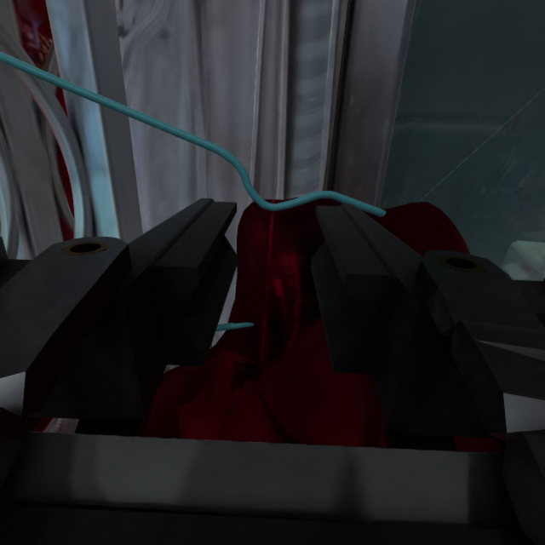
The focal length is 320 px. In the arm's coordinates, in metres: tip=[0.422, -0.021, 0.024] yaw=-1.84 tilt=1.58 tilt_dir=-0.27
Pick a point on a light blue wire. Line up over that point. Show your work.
Light blue wire: pixel (22, 64)
Spot straight below the gripper: (267, 388)
Error right in the image ≈ -0.090 m
Error up in the image ≈ 0.027 m
Image right, in the arm's axes = (cos(yaw), sin(yaw)) = (cos(-1.84), sin(-1.84)) = (-0.266, -0.964)
Image up, in the arm's axes = (-sin(yaw), cos(yaw)) = (0.964, -0.266)
Move = error right × image right + error up × image up = -0.090 × (-0.266, -0.964) + 0.027 × (0.964, -0.266) = (0.050, 0.080) m
Goal = tip + move = (0.422, -0.021) + (0.050, 0.080) = (0.472, 0.059) m
Length of the move = √(0.050² + 0.080²) = 0.094 m
Lined up before the move (within 0.02 m)? 0.094 ≥ 0.02, so no
